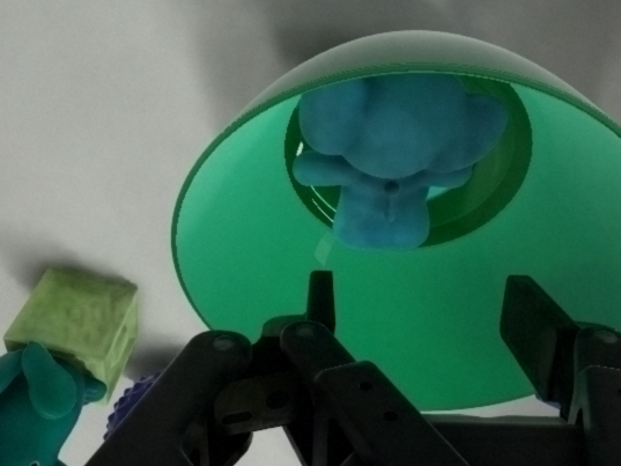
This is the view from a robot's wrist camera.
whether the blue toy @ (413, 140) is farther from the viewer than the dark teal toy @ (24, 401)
no

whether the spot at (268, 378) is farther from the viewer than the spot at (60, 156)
no

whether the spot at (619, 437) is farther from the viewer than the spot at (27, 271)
no

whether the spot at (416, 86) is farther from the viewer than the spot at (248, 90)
no

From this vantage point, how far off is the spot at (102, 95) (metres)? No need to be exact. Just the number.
0.23

